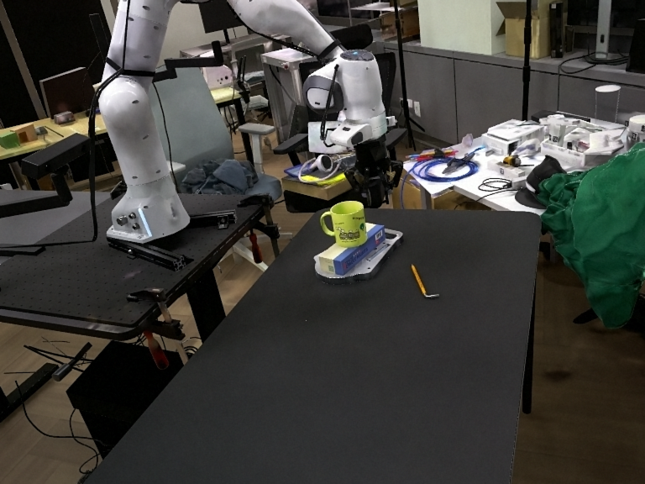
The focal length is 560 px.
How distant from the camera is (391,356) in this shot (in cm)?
114.5

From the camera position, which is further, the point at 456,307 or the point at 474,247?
the point at 474,247

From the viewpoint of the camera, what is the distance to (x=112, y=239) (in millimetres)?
1482

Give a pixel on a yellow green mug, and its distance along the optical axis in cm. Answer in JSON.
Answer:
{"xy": [344, 225], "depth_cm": 141.8}

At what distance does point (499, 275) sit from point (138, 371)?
3.614ft

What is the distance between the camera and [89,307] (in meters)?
1.25

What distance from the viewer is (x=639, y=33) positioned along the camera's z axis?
2.45 metres

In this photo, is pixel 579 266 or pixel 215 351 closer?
pixel 215 351

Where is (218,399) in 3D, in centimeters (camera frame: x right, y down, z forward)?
(-20.7, 31.4, 111.5)

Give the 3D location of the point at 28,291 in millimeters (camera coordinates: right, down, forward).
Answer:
(-712, 121, 1357)

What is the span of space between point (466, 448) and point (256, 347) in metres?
0.52

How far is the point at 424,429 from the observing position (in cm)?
96.4

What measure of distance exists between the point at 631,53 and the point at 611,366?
55.91 inches

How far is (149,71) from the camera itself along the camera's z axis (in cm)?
132.4

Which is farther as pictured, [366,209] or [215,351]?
[366,209]

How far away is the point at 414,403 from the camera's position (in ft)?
3.35

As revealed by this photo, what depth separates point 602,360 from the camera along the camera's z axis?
2.09 metres

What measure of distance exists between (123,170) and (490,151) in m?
1.35

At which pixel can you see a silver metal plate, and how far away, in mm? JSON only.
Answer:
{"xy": [369, 269], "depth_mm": 1423}
